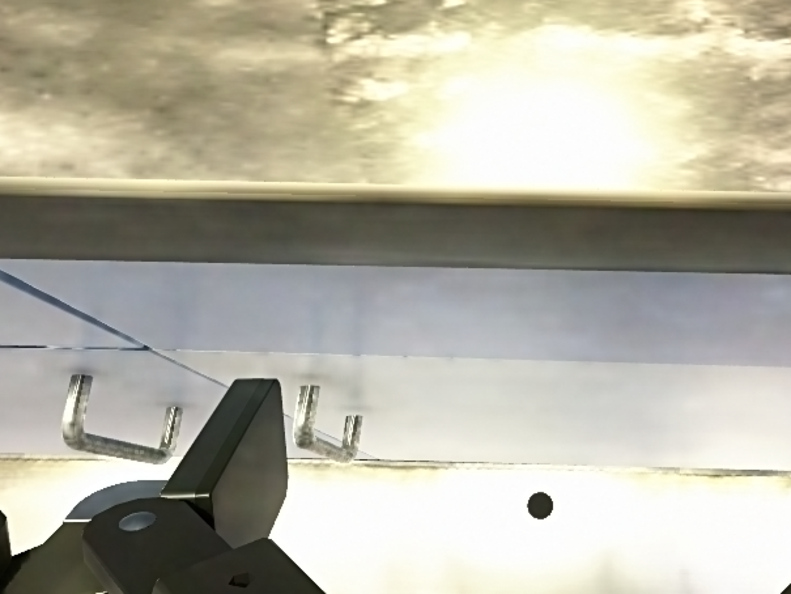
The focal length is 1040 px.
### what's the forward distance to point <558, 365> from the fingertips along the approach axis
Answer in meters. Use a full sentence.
Looking down the gripper's axis, the fingertips are behind point <558, 365> by 0.157 m.

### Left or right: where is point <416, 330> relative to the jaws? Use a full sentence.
To reach point <416, 330>, the hand has to go left.

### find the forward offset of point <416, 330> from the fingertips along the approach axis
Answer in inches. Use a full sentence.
Point <416, 330> lies ahead of the gripper tips, along the gripper axis, by 4.2 in.

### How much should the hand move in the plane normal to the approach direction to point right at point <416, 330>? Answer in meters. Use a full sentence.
In the gripper frame, pointing the fingers straight at point <416, 330> calls for a shift of 0.036 m left and 0.029 m down.

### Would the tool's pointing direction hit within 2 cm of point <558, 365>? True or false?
False

